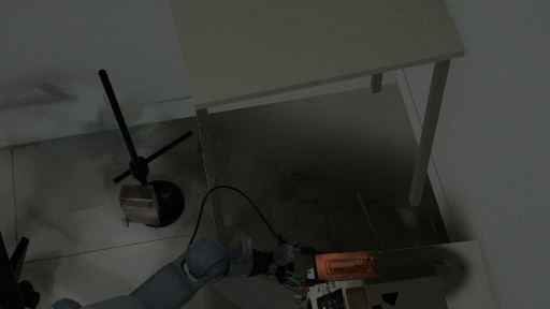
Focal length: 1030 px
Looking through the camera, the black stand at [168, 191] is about 3.0 m away.
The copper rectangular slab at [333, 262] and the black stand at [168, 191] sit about 0.7 m from each other.
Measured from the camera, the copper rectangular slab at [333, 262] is 2.5 m away.
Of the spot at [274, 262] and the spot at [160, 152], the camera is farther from the spot at [160, 152].
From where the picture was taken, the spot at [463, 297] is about 2.5 m away.
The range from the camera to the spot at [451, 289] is 2.5 m.
